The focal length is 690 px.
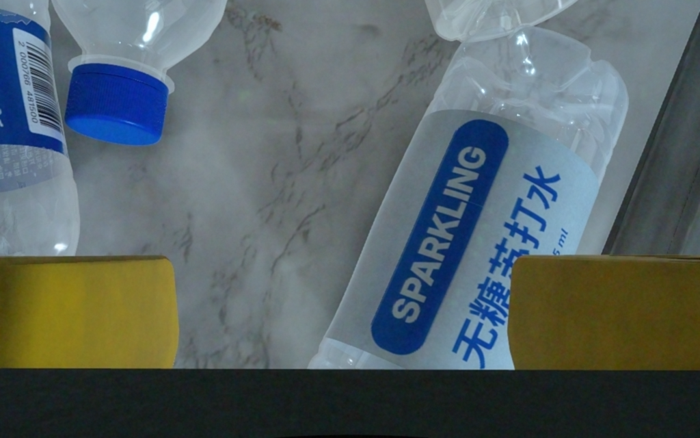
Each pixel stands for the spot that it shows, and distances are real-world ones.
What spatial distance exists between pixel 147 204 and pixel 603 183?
0.170 metres

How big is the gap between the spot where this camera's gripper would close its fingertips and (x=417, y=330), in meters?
0.081

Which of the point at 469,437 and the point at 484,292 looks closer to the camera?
the point at 469,437

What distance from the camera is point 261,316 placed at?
0.238 meters

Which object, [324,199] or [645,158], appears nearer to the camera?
[324,199]

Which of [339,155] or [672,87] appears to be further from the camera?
[672,87]

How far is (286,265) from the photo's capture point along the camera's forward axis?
24.3cm

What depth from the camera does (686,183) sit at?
0.290 metres

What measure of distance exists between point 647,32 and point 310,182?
152 millimetres

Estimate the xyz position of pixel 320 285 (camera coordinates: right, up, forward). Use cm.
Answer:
(-1.0, -2.3, 24.3)

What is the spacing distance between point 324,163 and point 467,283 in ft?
0.280

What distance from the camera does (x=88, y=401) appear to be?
0.73 inches

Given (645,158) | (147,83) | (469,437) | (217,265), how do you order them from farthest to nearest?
1. (645,158)
2. (217,265)
3. (147,83)
4. (469,437)

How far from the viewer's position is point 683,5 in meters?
0.285

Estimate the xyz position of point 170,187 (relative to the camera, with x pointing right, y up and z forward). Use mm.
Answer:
(-63, 11, 243)

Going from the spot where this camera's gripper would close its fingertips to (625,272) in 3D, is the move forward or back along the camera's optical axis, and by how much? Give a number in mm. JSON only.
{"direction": "back", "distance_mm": 45}

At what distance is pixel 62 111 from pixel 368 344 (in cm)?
14.0

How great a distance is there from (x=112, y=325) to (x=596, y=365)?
5.2cm

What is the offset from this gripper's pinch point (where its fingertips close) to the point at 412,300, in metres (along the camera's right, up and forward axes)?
(0.018, -0.011, 0.080)

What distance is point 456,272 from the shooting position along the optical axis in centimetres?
18.8

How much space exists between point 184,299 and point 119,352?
0.160 m

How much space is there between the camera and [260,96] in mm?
254

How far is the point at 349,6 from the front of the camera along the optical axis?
0.265 metres

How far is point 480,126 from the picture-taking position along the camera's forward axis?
20.2cm

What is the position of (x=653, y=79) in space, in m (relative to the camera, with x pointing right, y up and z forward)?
(0.122, 0.056, 0.277)

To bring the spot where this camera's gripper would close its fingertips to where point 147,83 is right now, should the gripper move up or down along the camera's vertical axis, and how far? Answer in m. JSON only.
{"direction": "up", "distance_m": 0.053}

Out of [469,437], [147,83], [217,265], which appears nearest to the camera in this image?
[469,437]
